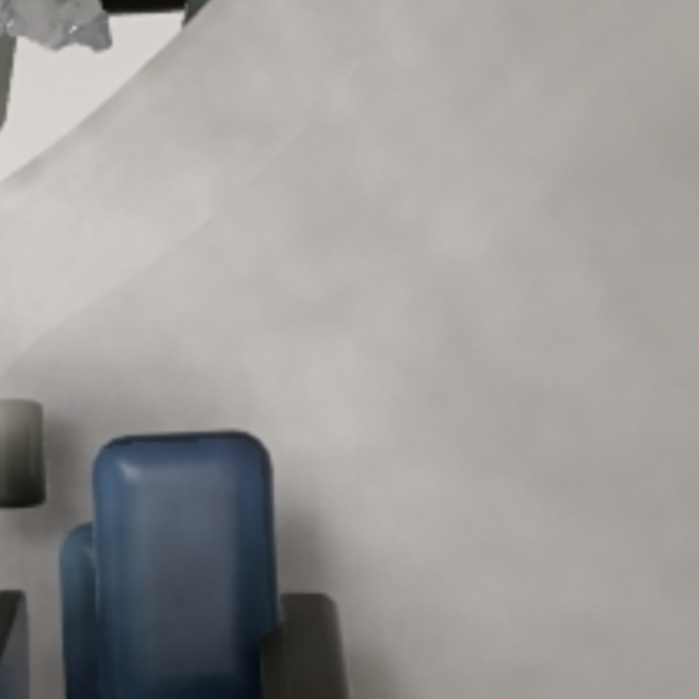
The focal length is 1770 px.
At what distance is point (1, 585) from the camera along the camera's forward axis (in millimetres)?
160

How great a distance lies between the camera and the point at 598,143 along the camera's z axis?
168 millimetres

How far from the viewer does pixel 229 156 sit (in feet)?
0.531

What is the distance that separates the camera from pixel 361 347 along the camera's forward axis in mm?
165

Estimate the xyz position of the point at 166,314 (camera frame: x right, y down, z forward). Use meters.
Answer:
(-0.017, -0.003, 0.161)

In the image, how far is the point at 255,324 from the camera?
0.536 feet

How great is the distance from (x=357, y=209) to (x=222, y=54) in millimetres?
19

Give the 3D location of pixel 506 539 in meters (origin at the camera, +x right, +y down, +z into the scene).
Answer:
(0.014, 0.018, 0.165)

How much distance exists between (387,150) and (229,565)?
0.163 feet

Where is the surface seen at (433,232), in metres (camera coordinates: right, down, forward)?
(0.008, -0.011, 0.166)

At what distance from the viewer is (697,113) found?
169mm

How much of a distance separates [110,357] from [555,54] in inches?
1.98

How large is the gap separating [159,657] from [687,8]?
8.2 cm

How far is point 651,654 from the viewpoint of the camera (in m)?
0.165

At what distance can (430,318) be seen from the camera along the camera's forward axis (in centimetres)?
16.6

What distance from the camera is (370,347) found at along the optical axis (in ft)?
0.541
